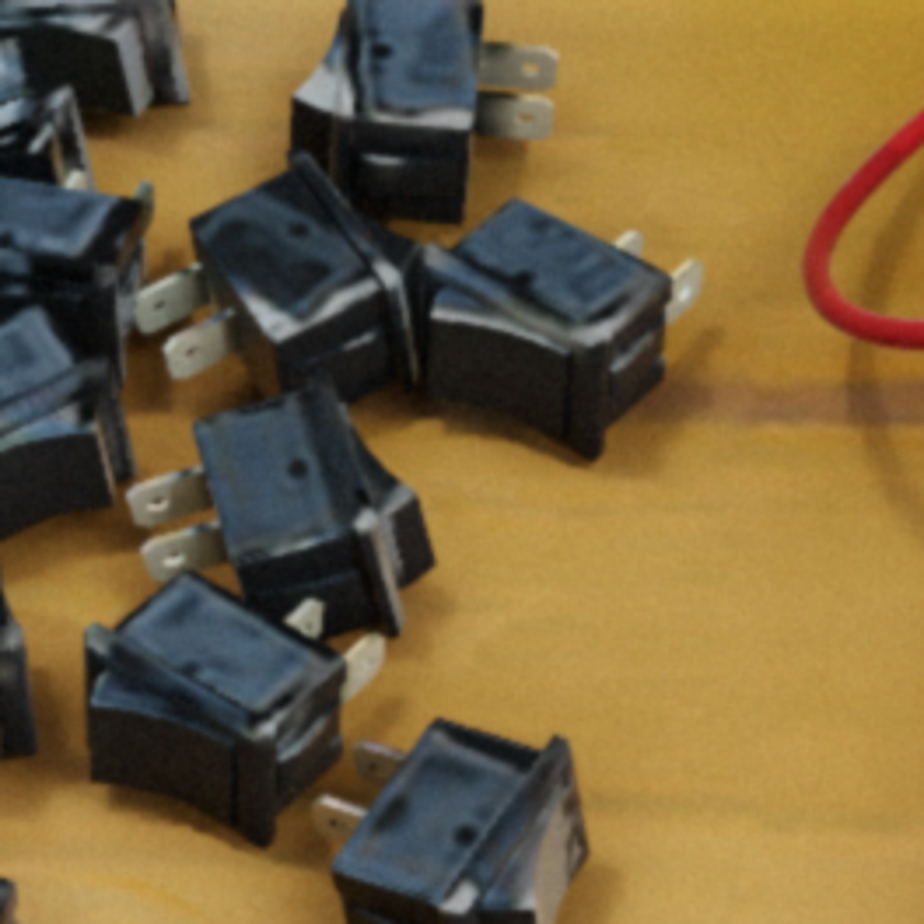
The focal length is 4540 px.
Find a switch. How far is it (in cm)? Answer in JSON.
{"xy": [348, 512], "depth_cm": 40.4}
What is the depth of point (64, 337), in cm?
41.9
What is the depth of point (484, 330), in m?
0.42
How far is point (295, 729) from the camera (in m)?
0.40
